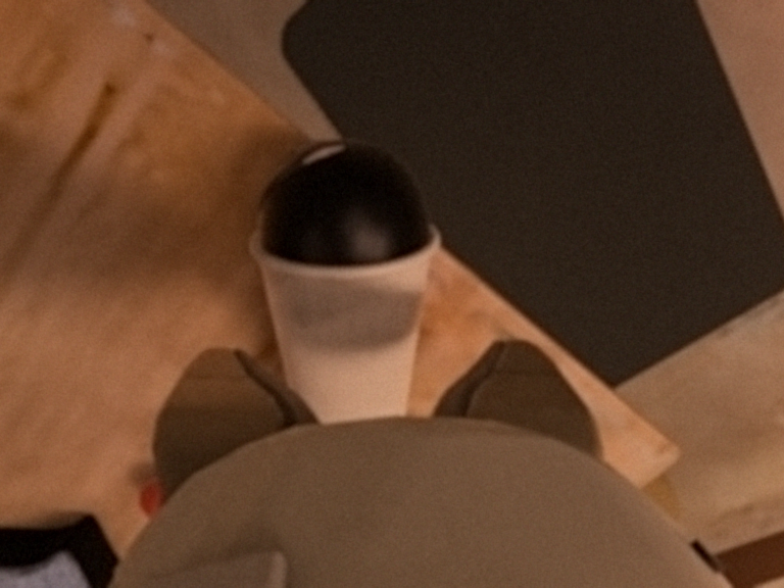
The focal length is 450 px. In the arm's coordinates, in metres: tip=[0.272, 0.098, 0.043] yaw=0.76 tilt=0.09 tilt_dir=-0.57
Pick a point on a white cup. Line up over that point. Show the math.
White cup: at (373, 310)
Spot straight below the gripper: (366, 342)
Offset right in the picture ≈ 0.002 m
Offset up in the picture ≈ 0.017 m
Picture right, in the arm's axes = (cos(yaw), sin(yaw)) = (cos(0.76), sin(0.76)) = (0.725, 0.689)
Picture up, in the arm's axes = (-sin(yaw), cos(yaw)) = (-0.689, 0.725)
Move = offset right × picture right + offset up × picture up = 0.002 × (0.725, 0.689) + 0.017 × (-0.689, 0.725) = (-0.010, 0.014) m
Target = tip + move = (0.272, 0.098) + (-0.010, 0.014) = (0.262, 0.112) m
Length of the move = √((-0.010)² + 0.014²) = 0.017 m
Lined up before moving (within 0.02 m)? 0.017 < 0.02, so yes
